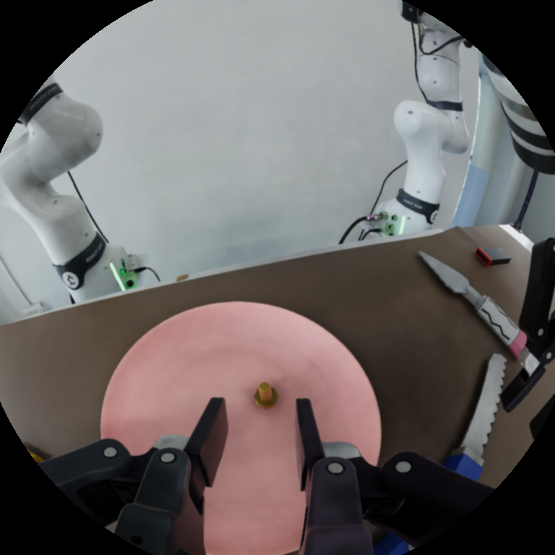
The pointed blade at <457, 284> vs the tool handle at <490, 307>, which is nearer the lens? The closer one is the tool handle.
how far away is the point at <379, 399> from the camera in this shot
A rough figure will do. Approximately 5 in.
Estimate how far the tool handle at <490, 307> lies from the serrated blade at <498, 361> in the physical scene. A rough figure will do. Best guess: 3 in.
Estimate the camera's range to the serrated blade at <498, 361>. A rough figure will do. Roughly 5 in.
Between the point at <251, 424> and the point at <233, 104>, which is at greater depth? It's the point at <233, 104>.
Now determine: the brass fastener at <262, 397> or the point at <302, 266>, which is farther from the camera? The point at <302, 266> is the farther one.
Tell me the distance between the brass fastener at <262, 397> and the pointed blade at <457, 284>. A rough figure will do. I'd say 11 in.
